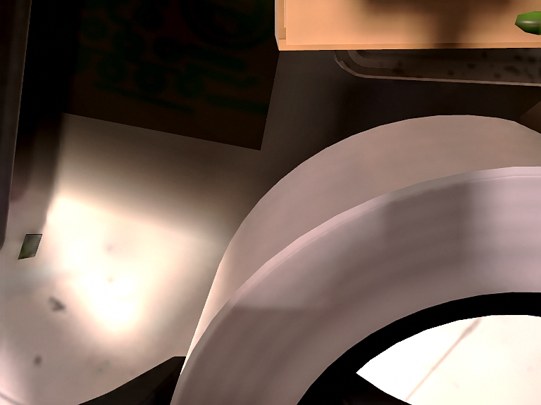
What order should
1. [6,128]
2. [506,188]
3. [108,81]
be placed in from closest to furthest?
1. [506,188]
2. [6,128]
3. [108,81]

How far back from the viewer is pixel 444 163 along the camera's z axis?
8.7cm

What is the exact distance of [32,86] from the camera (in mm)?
467

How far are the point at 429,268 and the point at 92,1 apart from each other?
0.427 m

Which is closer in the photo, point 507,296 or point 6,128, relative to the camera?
point 507,296

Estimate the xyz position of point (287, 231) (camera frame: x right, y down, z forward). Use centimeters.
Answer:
(0.3, 0.4, 9.2)

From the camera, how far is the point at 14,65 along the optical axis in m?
0.395

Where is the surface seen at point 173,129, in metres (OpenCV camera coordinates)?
(-0.077, -0.058, 0.476)

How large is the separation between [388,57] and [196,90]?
0.163m

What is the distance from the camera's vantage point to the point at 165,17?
452 mm

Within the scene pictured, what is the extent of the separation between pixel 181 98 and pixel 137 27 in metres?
0.062

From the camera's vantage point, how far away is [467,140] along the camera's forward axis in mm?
99

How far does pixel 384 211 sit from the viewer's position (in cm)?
8.2

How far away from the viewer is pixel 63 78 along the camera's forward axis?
465 millimetres

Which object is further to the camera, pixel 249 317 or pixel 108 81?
pixel 108 81

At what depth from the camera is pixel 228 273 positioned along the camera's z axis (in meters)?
0.104
